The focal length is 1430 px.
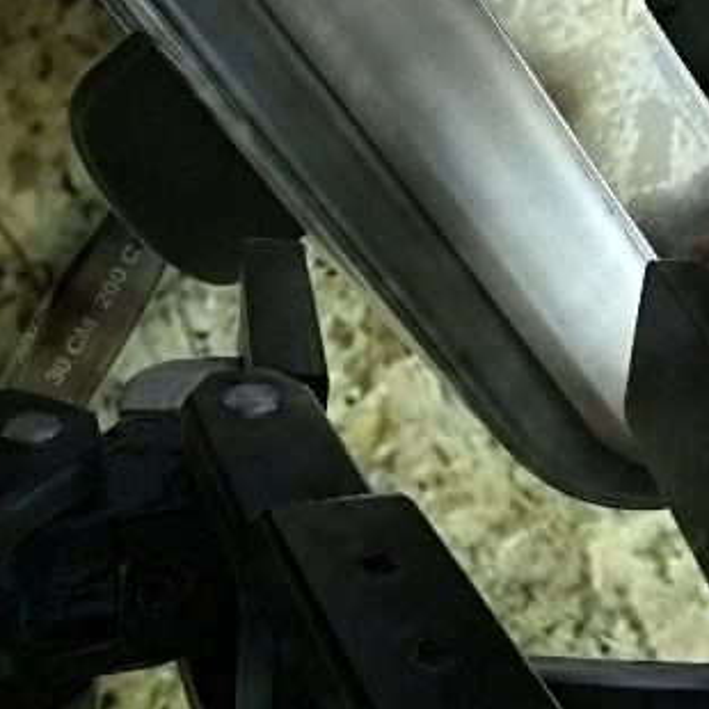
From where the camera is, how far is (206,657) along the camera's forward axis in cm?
12.8

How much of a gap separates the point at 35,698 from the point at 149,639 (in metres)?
0.01

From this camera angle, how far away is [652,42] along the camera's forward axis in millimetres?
212

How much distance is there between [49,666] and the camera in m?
0.12

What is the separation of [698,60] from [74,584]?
0.503ft

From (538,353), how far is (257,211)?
0.206ft

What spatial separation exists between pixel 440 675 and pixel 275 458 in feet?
0.10

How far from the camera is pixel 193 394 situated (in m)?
0.12

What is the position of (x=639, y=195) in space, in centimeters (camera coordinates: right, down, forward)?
(4.4, -2.5, 22.2)

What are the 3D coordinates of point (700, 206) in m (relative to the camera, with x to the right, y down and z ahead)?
(0.054, -0.023, 0.226)

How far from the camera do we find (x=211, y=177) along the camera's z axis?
24.6cm

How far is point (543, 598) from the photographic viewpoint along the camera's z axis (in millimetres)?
495

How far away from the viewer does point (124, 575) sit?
0.12 metres

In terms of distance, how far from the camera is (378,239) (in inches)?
7.99

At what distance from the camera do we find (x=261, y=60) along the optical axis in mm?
184

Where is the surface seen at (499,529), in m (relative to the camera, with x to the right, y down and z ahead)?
(0.046, 0.055, 0.478)
